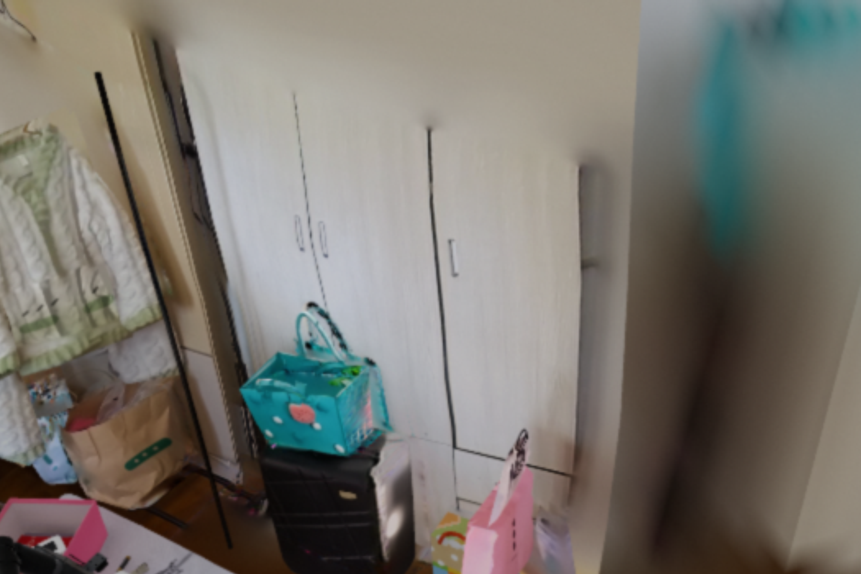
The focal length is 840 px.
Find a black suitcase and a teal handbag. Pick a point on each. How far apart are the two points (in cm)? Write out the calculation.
Black suitcase: at (353, 504), depth ≈ 220.1 cm
Teal handbag: at (300, 407), depth ≈ 215.2 cm
Offset across the image ≈ 28.8 cm
Depth offset = 220.1 - 215.2 = 4.9 cm
Total distance = sqrt(offset across the image^2 + depth offset^2) = sqrt(28.8^2 + 4.9^2) = 29.2 cm
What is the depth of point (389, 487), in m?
2.233
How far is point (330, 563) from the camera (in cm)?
237.0
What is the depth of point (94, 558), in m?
1.558
